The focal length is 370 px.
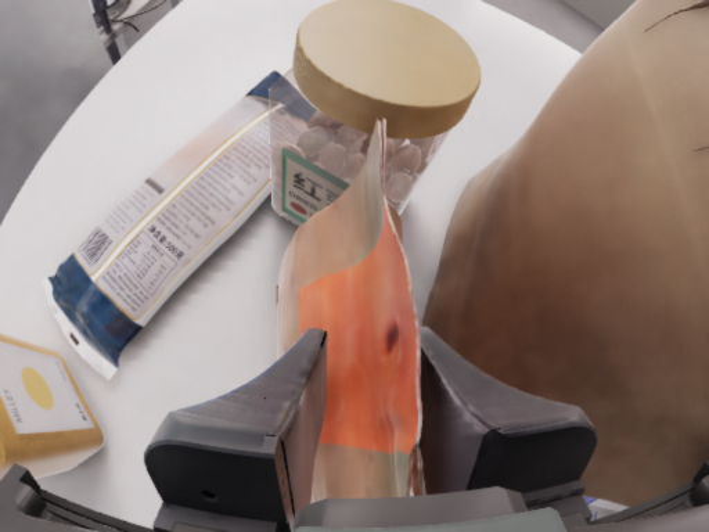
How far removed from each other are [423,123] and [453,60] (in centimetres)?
4.4

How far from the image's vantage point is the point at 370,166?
12.1cm

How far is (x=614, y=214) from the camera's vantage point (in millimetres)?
94

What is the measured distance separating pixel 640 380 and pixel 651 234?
0.137 ft

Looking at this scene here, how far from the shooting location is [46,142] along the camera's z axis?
20.48 inches

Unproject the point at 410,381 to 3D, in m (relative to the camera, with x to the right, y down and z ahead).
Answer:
(0.013, 0.028, 0.085)

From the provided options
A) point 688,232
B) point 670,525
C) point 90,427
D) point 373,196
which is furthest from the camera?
point 90,427

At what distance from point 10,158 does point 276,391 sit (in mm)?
774

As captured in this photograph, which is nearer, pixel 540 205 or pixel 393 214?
pixel 540 205

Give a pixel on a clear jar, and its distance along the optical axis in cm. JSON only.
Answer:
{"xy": [388, 75], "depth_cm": 14.4}

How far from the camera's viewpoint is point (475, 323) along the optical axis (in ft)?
0.597

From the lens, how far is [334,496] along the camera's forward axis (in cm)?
10.8

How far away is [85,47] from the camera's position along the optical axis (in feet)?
1.394

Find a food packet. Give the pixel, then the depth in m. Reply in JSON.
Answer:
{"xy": [189, 183], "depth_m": 0.249}

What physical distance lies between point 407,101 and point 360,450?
0.133 m

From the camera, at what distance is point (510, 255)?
0.156 meters

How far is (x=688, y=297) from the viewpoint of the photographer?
67 millimetres

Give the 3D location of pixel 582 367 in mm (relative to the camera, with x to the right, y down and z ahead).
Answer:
(77, 34, 105)

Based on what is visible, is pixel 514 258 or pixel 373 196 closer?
pixel 373 196
